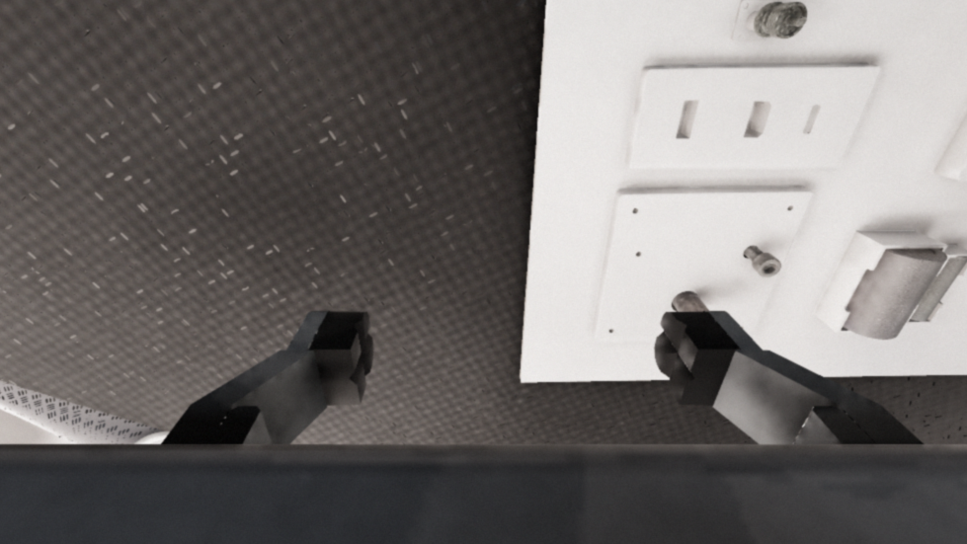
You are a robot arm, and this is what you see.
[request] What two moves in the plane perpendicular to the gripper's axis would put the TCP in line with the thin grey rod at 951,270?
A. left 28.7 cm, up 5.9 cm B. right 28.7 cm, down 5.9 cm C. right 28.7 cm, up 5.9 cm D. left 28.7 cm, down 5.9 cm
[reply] B. right 28.7 cm, down 5.9 cm
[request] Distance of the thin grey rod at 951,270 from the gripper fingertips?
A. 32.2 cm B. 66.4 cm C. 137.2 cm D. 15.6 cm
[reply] A. 32.2 cm
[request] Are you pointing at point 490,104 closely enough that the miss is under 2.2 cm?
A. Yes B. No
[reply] B. No
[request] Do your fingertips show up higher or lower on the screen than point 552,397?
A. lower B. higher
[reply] B. higher
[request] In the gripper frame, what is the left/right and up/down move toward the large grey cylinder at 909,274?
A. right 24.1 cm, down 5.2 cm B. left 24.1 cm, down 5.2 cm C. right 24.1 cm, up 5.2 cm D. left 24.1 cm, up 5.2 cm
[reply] A. right 24.1 cm, down 5.2 cm
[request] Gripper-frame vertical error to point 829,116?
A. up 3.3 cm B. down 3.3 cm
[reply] A. up 3.3 cm
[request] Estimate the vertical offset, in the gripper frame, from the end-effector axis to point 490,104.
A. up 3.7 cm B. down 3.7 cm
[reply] A. up 3.7 cm
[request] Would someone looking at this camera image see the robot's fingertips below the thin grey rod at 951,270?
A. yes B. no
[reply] A. yes
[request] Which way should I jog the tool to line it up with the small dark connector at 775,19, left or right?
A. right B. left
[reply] A. right
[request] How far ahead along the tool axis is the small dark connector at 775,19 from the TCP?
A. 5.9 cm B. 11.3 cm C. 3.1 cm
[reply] B. 11.3 cm
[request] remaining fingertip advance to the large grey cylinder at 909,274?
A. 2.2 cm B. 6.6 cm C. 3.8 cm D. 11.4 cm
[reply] D. 11.4 cm
